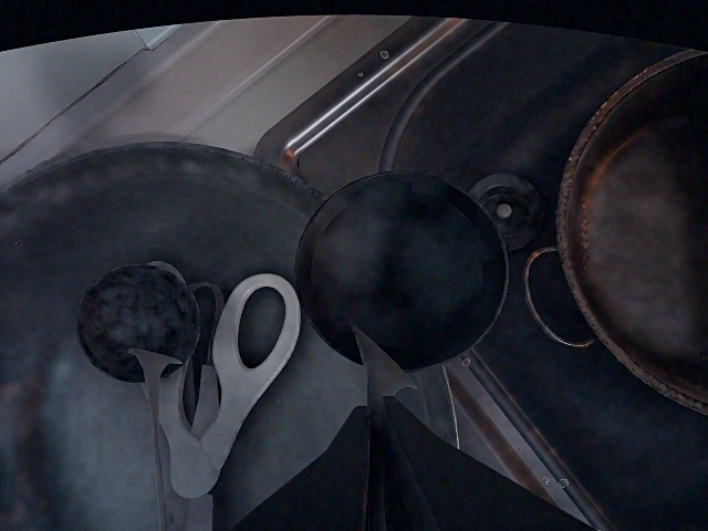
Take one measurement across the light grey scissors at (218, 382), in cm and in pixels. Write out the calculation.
Physical span ≈ 12.3 cm
Edge pixels: (172, 485), (268, 273)
Apparent span = sqrt((268 - 172)^2 + (485 - 273)^2) = 233 px
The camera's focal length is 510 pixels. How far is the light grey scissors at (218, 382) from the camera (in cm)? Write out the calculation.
Distance from the camera = focal length * physical span / apparent span = 510 * 12.3 / 233 = 26.9 cm
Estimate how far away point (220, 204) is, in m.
0.269
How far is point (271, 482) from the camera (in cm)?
29.2
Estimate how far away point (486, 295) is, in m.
0.168
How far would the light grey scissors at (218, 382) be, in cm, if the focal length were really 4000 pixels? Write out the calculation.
Distance from the camera = focal length * physical span / apparent span = 4000 * 12.3 / 233 = 211.2 cm
